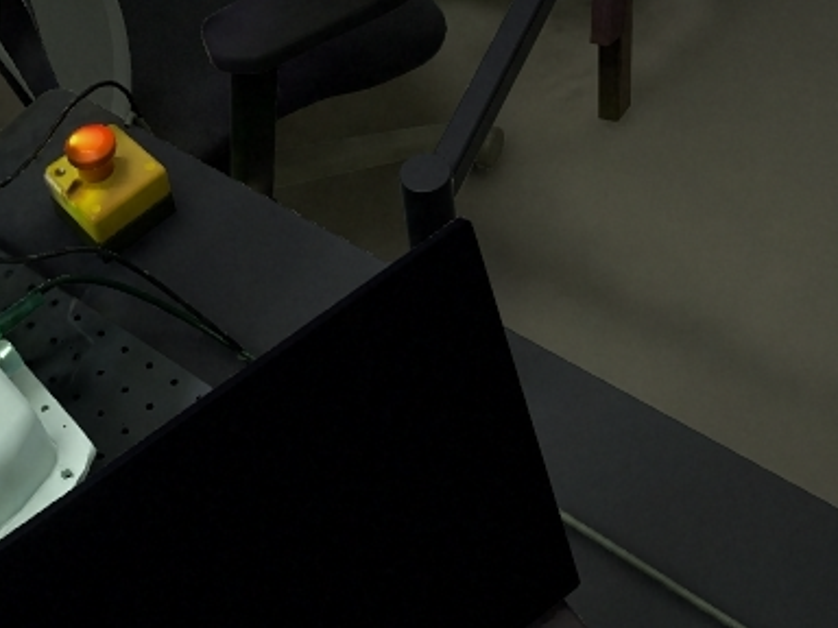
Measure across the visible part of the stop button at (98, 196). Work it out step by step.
Physical size ≈ 8.4 cm
Edge pixels: (69, 226), (145, 150)
Apparent size = √((145 − 69)² + (226 − 150)²) = 107 px
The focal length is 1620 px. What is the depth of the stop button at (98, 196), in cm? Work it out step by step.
Depth = focal length × physical size / apparent size = 1620 × 8.4 / 107 = 127.2 cm
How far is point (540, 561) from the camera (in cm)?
85.3
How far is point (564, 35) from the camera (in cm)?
236.6
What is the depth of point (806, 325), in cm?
202.0
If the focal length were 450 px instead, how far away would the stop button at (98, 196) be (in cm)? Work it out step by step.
Depth = focal length × physical size / apparent size = 450 × 8.4 / 107 = 35.3 cm
